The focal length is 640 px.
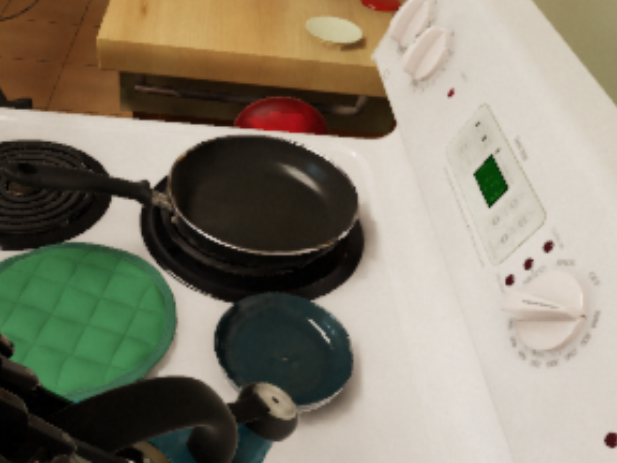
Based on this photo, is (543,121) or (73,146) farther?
(73,146)

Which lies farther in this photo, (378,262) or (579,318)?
(378,262)

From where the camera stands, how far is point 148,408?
26.7cm

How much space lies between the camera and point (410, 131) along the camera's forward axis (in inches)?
25.86

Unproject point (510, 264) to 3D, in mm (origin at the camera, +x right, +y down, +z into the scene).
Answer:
(140, 25, 466)

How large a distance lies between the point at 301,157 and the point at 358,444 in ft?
1.177

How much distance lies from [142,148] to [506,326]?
0.503 metres

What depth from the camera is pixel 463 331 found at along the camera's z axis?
24.21 inches

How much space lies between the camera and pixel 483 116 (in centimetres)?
55.9

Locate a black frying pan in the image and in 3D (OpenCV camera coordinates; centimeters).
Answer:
(256, 191), at (-6.1, -4.4, 73.4)

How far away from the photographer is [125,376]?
0.521 meters

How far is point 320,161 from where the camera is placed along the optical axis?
75.6 centimetres

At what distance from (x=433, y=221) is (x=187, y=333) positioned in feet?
0.789

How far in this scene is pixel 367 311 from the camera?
0.644 m

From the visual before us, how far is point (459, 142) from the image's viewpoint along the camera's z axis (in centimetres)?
57.5

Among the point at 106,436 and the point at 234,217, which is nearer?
the point at 106,436

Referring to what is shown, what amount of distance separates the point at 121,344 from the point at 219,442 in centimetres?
25.9

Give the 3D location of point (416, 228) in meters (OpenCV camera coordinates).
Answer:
(0.119, -0.002, 0.740)
